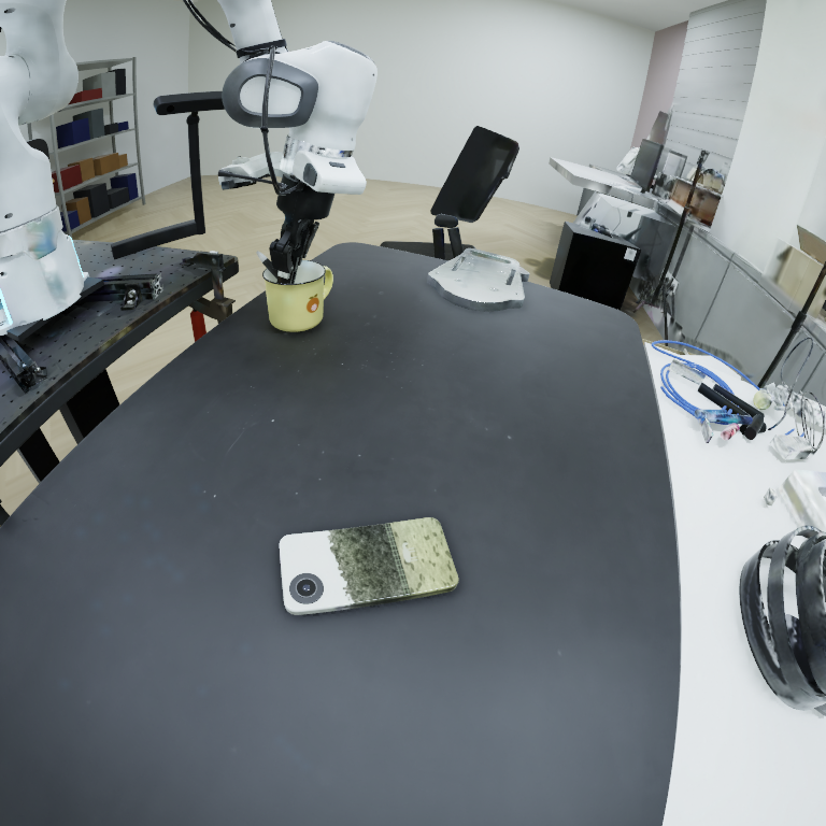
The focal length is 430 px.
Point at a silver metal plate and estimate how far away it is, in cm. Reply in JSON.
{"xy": [451, 282], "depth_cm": 77.2}
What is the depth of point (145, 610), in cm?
28.8
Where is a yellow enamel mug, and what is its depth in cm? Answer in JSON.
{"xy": [298, 300], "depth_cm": 58.1}
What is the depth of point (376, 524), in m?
0.391
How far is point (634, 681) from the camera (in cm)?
28.3
